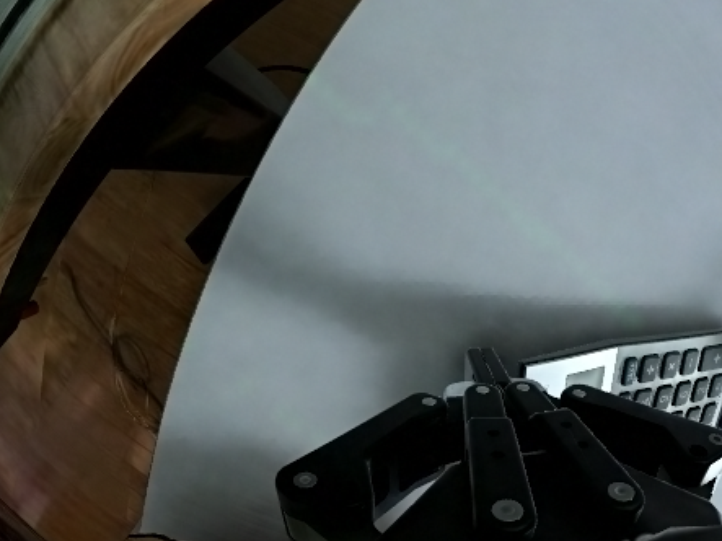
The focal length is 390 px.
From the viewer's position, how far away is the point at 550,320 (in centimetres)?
16.0

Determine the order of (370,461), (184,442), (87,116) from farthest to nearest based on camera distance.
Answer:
(184,442) → (87,116) → (370,461)

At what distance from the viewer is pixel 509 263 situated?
0.516 ft

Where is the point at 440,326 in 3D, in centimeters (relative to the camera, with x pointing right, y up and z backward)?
(3.4, -2.4, -16.6)

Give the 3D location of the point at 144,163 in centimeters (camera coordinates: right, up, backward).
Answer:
(-18.2, 8.8, -28.7)

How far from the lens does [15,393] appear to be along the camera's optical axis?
118.8 centimetres

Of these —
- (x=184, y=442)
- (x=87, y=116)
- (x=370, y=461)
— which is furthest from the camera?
(x=184, y=442)

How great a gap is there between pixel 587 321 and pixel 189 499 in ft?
0.83

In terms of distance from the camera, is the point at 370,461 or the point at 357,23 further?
the point at 357,23

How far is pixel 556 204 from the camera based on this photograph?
0.15m

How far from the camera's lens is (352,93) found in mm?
151

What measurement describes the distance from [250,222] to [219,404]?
0.09m

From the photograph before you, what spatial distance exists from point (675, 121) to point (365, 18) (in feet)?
0.49

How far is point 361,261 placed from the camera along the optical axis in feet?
0.54

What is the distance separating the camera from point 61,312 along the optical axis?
1.06 m

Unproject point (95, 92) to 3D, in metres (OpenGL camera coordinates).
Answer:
(-0.137, 0.090, -0.156)

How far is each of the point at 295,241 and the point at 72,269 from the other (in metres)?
1.23

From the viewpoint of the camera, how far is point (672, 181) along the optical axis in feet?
0.46

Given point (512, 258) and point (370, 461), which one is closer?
point (370, 461)

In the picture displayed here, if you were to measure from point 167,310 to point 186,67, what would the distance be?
925mm

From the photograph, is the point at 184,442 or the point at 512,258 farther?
the point at 184,442

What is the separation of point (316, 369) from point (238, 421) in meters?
0.06

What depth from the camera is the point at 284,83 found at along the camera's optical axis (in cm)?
85.4
